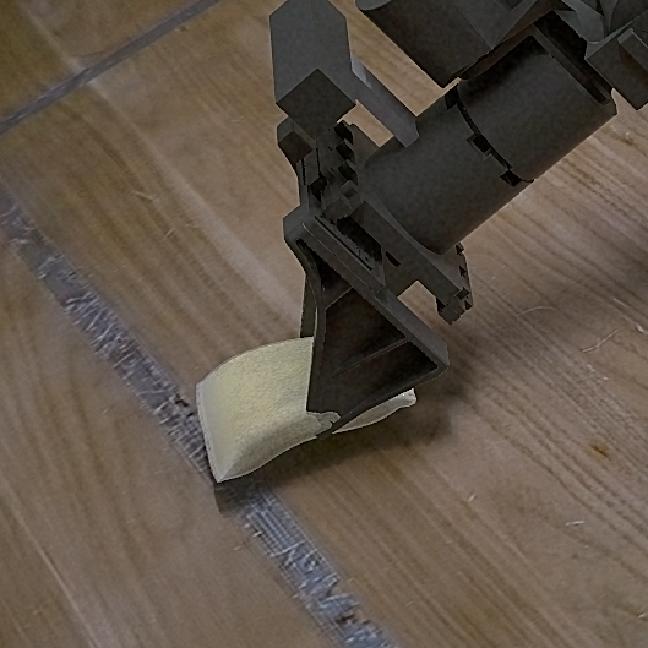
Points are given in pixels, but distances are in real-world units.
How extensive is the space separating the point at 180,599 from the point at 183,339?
231mm

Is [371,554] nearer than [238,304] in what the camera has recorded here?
Yes

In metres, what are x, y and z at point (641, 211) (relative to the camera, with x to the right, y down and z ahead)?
(0.156, -0.055, 1.590)

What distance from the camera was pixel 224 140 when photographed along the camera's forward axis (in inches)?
73.27

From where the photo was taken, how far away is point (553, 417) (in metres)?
1.478

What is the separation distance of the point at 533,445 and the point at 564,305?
10.8 cm

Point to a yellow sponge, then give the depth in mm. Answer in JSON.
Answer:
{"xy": [267, 419], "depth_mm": 1509}

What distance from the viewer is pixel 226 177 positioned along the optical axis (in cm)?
182.2

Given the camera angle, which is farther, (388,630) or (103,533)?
(103,533)

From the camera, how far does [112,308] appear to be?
175.6cm

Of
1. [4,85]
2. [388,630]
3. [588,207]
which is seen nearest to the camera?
[388,630]

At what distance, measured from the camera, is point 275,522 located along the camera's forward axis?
4.956 feet

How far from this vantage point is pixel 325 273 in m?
1.462

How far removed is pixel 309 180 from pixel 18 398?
32.1 centimetres

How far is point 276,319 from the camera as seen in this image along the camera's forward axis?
166.6 cm

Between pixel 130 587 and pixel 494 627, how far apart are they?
0.223 metres

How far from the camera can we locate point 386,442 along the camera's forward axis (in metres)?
1.523

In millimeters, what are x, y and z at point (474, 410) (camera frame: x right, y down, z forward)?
(70, 41, 1511)
